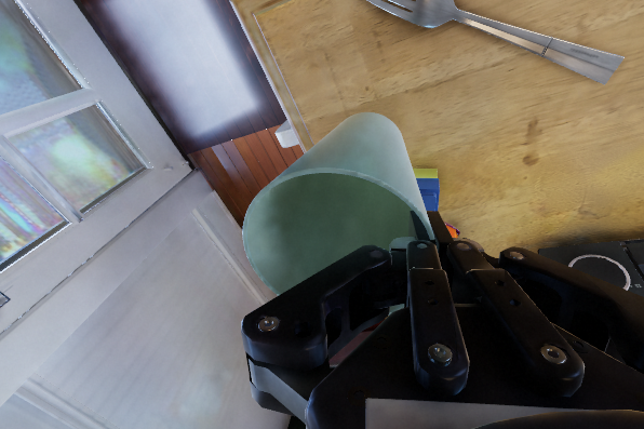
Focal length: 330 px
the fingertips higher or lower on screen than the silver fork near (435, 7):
lower
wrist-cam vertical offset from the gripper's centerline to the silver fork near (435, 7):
5 in up
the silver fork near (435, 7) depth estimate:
9 in
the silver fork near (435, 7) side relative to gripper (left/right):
right
